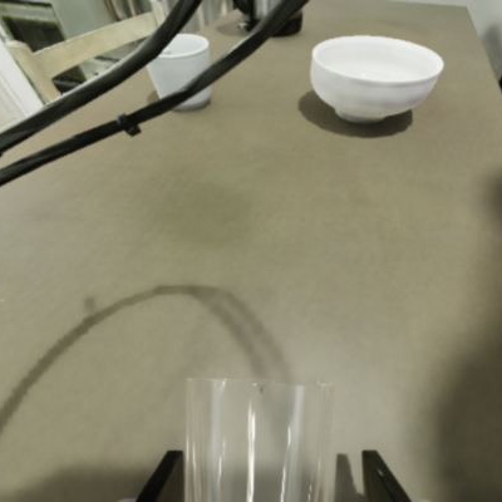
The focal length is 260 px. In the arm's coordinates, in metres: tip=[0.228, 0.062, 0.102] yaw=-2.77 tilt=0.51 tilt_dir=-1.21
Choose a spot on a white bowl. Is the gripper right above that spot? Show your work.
White bowl: at (359, 90)
Where the gripper would land: (270, 454)
Offset right in the image: about 0.107 m
Offset up in the image: about 0.333 m
Image right, in the arm's axes = (cos(yaw), sin(yaw)) = (cos(-2.77), sin(-2.77)) = (-0.932, -0.363)
Image up, in the arm's axes = (-sin(yaw), cos(yaw)) = (0.363, -0.932)
Move = offset right * image right + offset up * image up = 0.107 * (-0.932, -0.363) + 0.333 * (0.363, -0.932) = (0.021, -0.349) m
Target = tip + move = (0.228, 0.062) + (0.021, -0.349) = (0.249, -0.287) m
Length of the move = sqrt(0.021^2 + (-0.349)^2) = 0.350 m
Lined up (within 0.02 m)? 0.350 >= 0.02, so no
